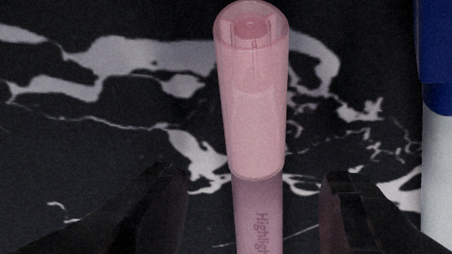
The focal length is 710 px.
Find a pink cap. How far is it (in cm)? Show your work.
Location: (250, 125)
Edge pixels: (220, 93), (287, 85)
Size in the image = √((287 − 220)² + (93 − 85)²) = 67 px
Actual size ≈ 1.2 cm
Distance = focal length × actual size / size in the image = 710 × 1.2 / 67 = 12.7 cm
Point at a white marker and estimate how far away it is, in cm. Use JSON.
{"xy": [438, 139], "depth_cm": 13.4}
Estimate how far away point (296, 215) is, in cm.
17.5
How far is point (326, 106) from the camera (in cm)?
14.3
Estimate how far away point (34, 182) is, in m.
0.168
